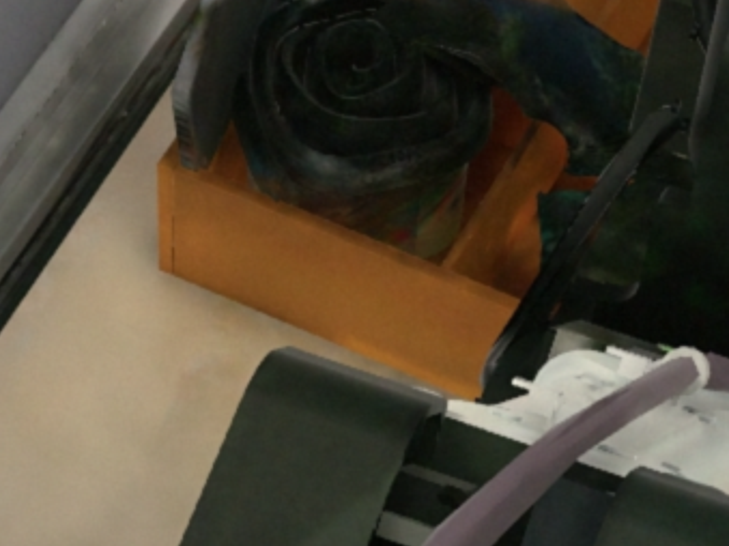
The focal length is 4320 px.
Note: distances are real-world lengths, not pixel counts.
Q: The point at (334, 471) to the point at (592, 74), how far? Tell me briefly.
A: About 0.51 metres.
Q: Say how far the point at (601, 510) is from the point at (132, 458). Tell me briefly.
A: Roughly 0.51 metres in a straight line.
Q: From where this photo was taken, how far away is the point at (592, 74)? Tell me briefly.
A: Depth: 1.21 metres.
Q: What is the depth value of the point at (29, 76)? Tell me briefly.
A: Its depth is about 1.36 metres.
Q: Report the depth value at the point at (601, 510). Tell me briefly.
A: Around 0.72 metres.
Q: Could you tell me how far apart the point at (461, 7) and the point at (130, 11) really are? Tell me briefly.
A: Straight line: 0.19 metres.
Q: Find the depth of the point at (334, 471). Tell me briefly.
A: About 0.71 metres.
